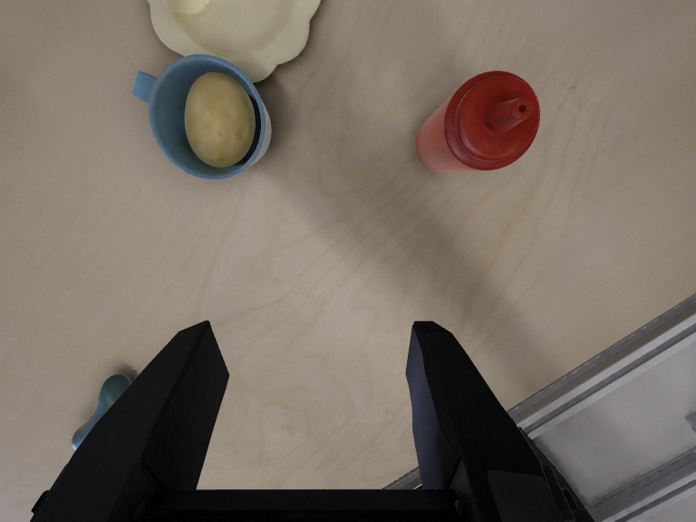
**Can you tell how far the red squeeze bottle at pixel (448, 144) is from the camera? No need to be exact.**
The range from the camera to the red squeeze bottle at pixel (448, 144) is 0.13 m.

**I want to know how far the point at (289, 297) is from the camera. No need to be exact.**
The point at (289, 297) has a depth from the camera of 0.23 m.

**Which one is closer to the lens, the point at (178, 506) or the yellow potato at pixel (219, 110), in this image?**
When the point at (178, 506) and the yellow potato at pixel (219, 110) are compared by distance to the camera, the closer is the point at (178, 506).

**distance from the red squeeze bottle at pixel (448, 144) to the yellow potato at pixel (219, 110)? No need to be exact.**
The 3D distance between the red squeeze bottle at pixel (448, 144) and the yellow potato at pixel (219, 110) comes to 0.11 m.

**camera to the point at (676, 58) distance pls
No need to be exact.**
As far as I can tell, the point at (676, 58) is 0.19 m from the camera.

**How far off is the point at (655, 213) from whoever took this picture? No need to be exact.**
In camera coordinates, the point at (655, 213) has a depth of 0.22 m.

